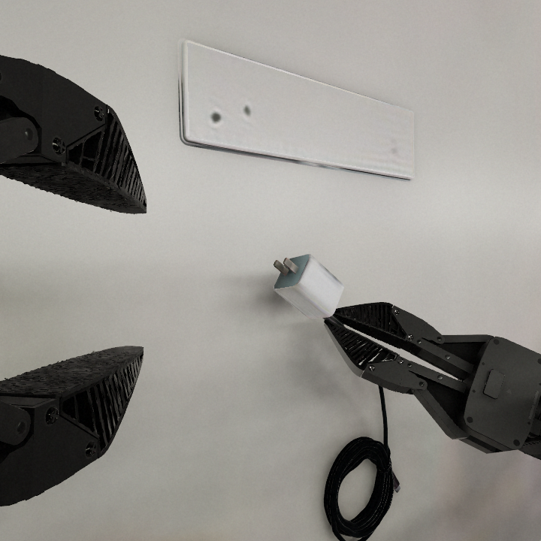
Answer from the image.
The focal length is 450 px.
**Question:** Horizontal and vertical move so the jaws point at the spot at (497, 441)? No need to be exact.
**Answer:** 0.20m right and 0.12m down in the gripper frame.

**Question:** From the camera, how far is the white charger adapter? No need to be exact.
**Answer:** The depth is 0.37m.

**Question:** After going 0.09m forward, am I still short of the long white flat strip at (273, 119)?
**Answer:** Yep.

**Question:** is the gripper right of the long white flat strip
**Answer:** Nope.

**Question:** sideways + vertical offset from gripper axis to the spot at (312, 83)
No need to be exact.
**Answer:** It's 0.06m right and 0.20m up in the gripper's frame.

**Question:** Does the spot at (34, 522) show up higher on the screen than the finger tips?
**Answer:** Nope.

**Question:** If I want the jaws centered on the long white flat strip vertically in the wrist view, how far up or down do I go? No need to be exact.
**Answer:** Just 0.15m up.

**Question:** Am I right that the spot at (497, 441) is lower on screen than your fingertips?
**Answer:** Yep.

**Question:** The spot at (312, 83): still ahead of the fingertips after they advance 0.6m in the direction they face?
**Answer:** Nope.

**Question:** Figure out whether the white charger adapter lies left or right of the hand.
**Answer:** The answer is right.

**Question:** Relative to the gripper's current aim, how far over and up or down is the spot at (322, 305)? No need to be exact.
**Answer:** Just 0.07m right and 0.02m down.

